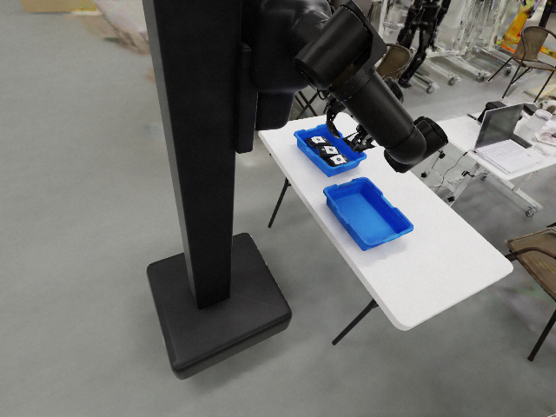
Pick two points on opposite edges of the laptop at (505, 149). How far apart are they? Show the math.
Actual span ≈ 37.2 cm
Endpoints: (493, 109), (513, 171)
Span in pixels = √((513 − 493)² + (171 − 109)²) = 65 px
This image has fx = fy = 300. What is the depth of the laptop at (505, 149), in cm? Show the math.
Distance from the camera = focal length × actual span ÷ span in pixels = 300 × 37.2 ÷ 65 = 171.7 cm
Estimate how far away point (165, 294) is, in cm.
143.3
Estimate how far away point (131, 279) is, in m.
1.75
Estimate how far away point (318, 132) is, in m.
1.56
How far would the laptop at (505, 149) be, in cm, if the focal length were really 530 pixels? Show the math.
Distance from the camera = focal length × actual span ÷ span in pixels = 530 × 37.2 ÷ 65 = 303.3 cm
